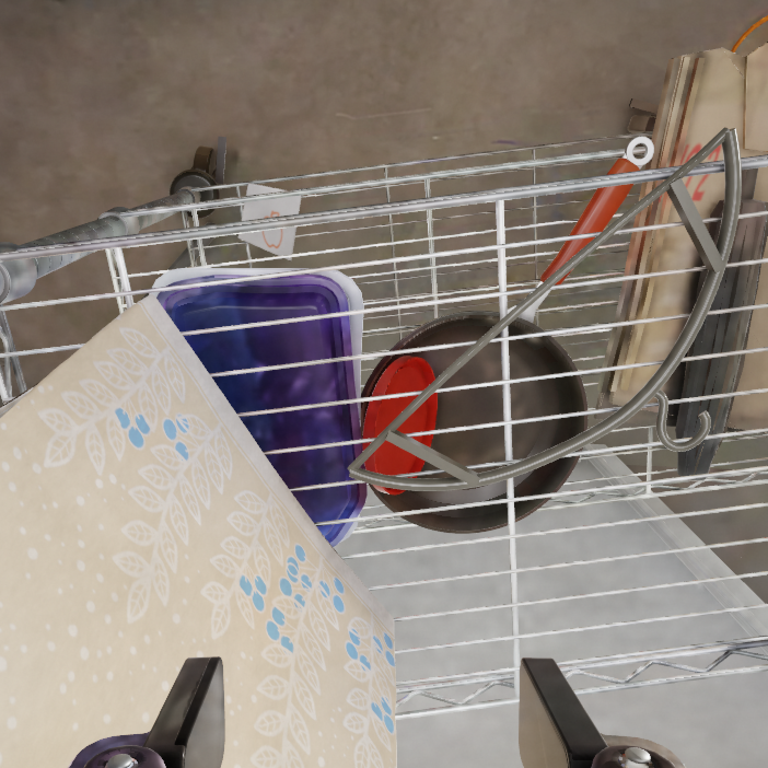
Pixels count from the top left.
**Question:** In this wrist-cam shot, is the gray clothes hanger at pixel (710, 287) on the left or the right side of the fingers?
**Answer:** right

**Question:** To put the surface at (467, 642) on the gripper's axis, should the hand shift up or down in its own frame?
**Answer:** down

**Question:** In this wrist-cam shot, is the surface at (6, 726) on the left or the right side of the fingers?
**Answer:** left

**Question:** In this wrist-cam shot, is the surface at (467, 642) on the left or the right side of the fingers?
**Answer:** right

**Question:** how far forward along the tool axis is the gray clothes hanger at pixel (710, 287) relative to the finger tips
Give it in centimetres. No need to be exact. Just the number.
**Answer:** 31

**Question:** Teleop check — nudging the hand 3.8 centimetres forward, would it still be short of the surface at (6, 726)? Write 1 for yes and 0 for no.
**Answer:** 1

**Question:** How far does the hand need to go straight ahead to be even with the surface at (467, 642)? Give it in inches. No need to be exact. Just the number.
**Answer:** 15

